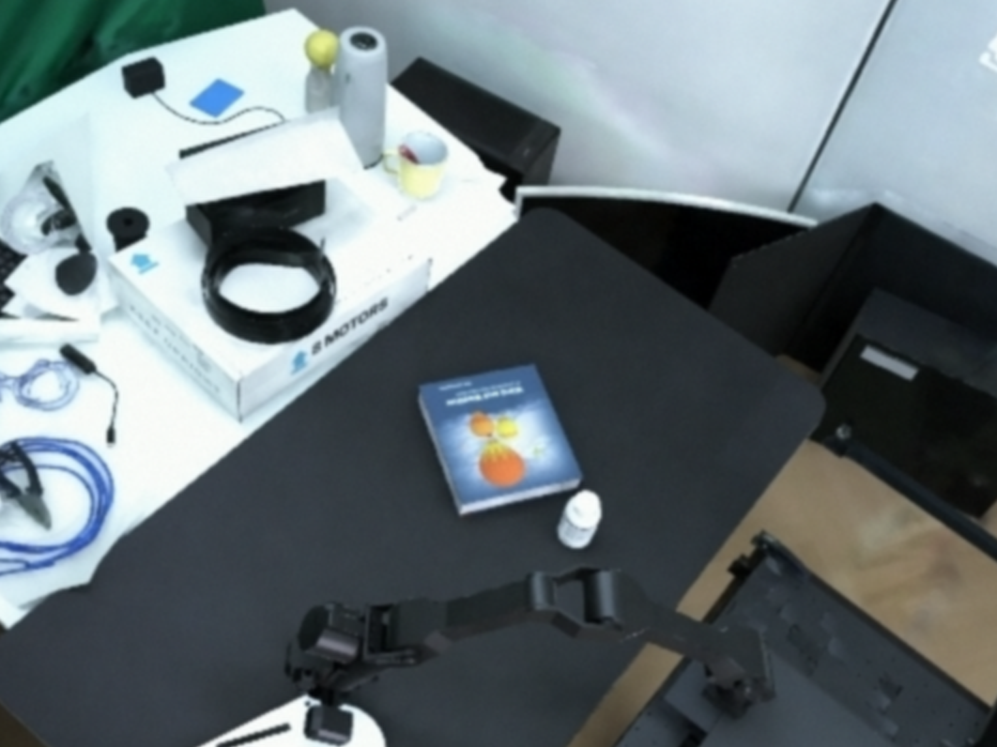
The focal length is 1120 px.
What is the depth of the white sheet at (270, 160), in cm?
185.4
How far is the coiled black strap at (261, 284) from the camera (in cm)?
177.2
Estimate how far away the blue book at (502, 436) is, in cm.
185.5
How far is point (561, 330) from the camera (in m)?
2.040
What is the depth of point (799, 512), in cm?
282.5
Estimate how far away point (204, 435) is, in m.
1.801
